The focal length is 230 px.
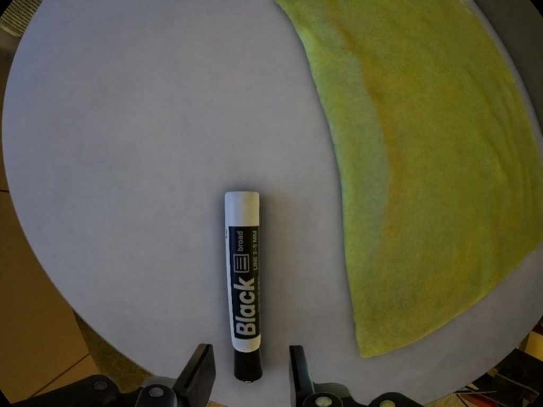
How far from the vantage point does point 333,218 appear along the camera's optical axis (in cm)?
13.1

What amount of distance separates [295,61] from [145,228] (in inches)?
5.94

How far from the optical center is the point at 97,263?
0.128 metres

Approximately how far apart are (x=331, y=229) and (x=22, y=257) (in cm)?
127.2

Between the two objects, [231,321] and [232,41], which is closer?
[231,321]

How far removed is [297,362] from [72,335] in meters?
1.388

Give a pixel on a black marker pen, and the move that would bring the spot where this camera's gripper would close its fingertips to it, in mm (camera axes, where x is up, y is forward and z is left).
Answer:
[249,285], offset (32, 23, 2)

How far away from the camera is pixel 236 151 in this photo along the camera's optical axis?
132 millimetres

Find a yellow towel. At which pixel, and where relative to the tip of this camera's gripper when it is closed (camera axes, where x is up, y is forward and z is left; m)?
(441,151), offset (0.111, 0.037, -0.129)

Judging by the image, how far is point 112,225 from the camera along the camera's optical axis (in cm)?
12.9

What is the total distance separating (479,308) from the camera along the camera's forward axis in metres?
0.130

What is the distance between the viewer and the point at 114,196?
0.130m

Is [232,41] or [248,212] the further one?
[232,41]

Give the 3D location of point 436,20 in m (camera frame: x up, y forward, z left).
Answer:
(0.188, 0.133, -0.169)

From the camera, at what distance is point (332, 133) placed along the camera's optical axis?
13.1 cm

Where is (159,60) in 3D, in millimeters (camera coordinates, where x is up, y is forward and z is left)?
(110, 135, 86)

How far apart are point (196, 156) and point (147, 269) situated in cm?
8.0

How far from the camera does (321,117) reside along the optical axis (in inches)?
5.29
